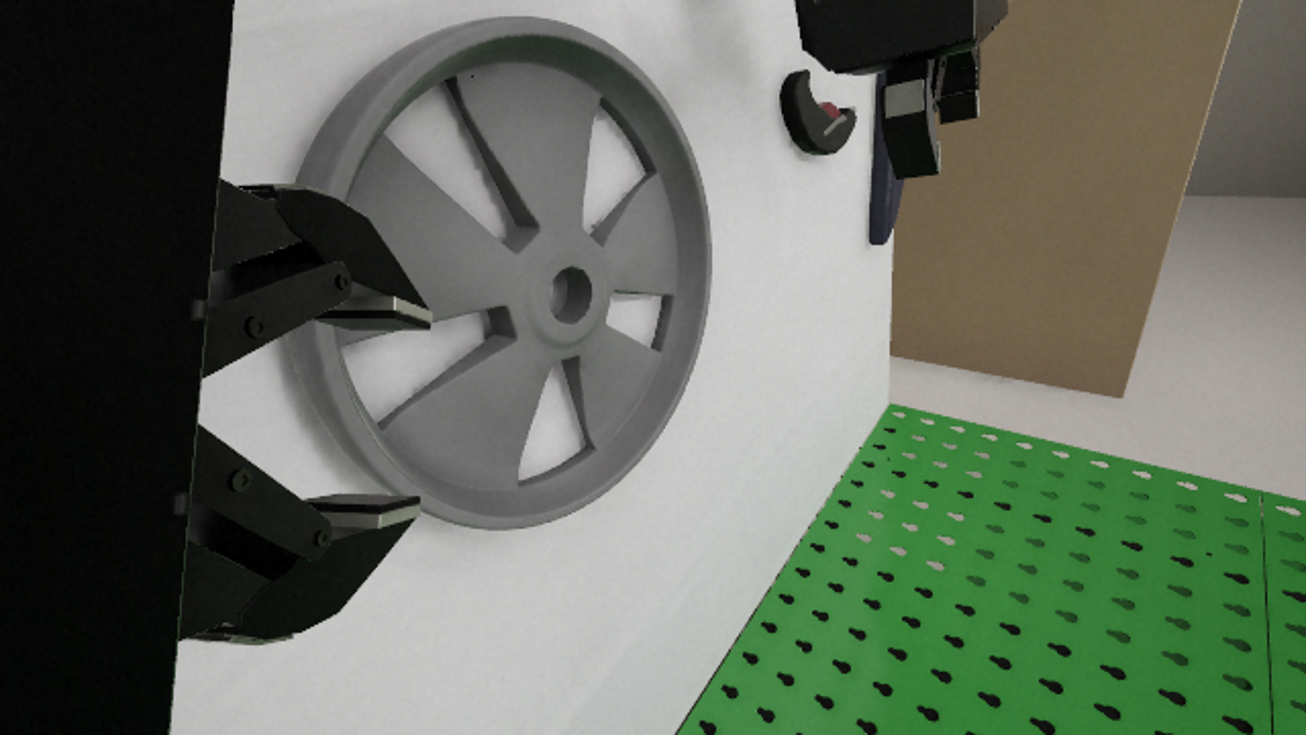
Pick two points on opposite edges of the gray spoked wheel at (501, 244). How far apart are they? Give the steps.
Physical size ≈ 26.6 cm
Edge pixels: (487, 530), (514, 16)
Size in pixels = √((514 - 487)² + (530 - 16)²) = 515 px
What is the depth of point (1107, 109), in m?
1.212
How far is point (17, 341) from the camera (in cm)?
4.9
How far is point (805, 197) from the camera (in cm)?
62.1
